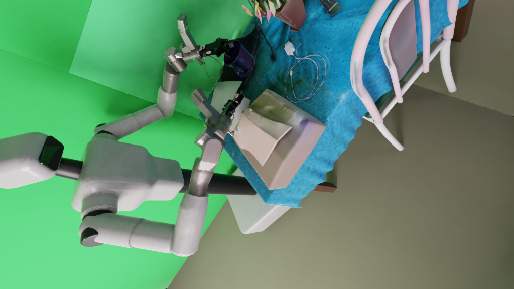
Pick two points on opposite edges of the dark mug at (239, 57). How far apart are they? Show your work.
True size ~ 8.6 cm
Opposite edges: (231, 66), (247, 50)
Size in pixels = sqrt((247 - 231)**2 + (66 - 50)**2) = 23 px
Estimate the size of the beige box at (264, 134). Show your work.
True size ~ 31.1 cm
Opposite edges: (239, 117), (304, 161)
Size in pixels = sqrt((304 - 239)**2 + (161 - 117)**2) = 78 px
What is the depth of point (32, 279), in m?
1.278
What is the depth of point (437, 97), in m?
1.046
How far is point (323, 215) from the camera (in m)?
1.309
